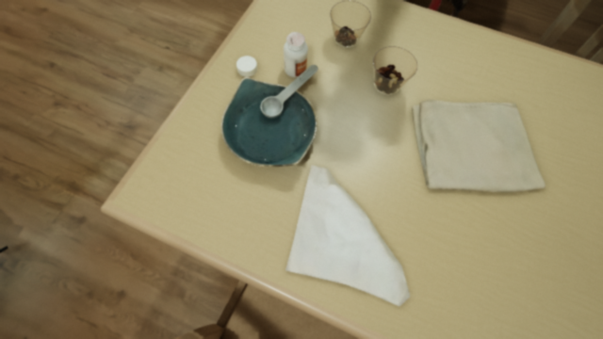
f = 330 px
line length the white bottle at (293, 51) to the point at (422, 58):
0.306 m
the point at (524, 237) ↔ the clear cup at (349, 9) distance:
0.582 m
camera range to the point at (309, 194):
0.603 m
